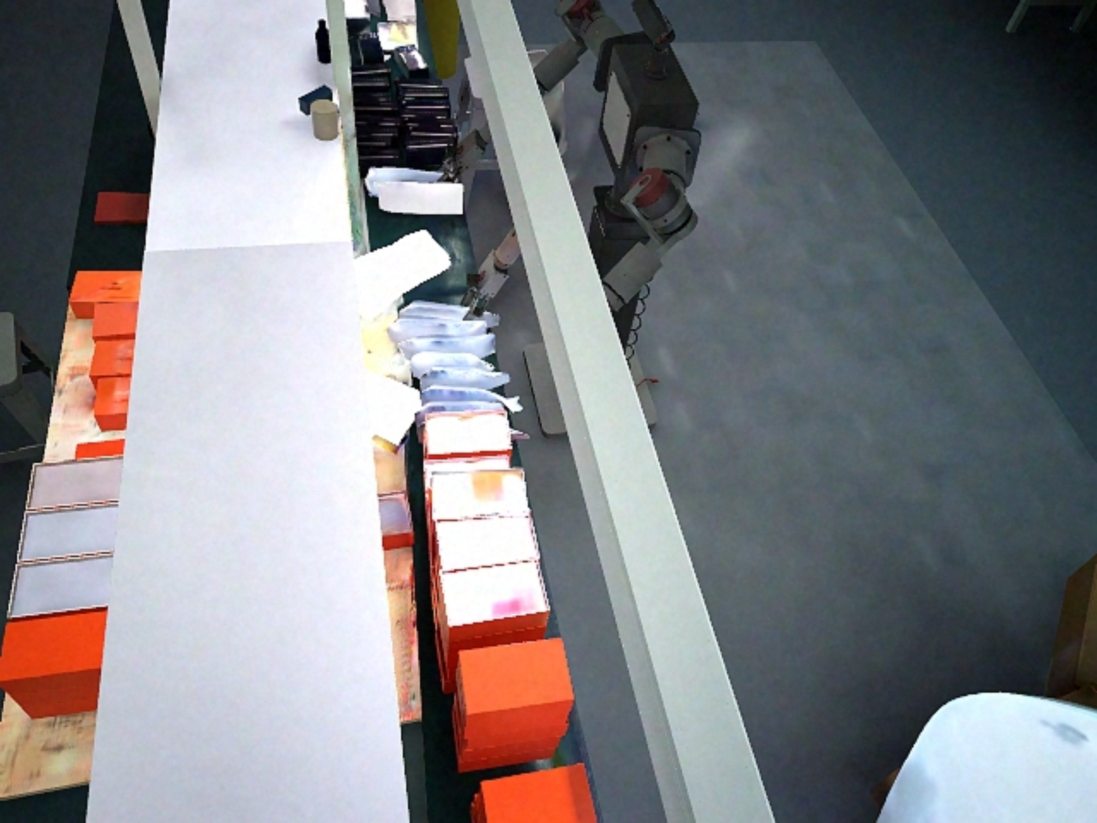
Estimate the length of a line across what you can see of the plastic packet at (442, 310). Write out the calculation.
Actual size ≈ 15.2 cm
Edge pixels: (406, 308), (465, 312)
Apparent size = sqrt((465 - 406)^2 + (312 - 308)^2) = 59 px
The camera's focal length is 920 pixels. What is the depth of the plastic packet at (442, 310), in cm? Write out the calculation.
Distance from the camera = focal length * actual size / apparent size = 920 * 15.2 / 59 = 237.0 cm
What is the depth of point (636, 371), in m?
3.386
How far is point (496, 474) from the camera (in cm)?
179.4
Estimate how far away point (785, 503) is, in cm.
313.1
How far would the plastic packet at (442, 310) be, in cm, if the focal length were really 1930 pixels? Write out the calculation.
Distance from the camera = focal length * actual size / apparent size = 1930 * 15.2 / 59 = 497.2 cm
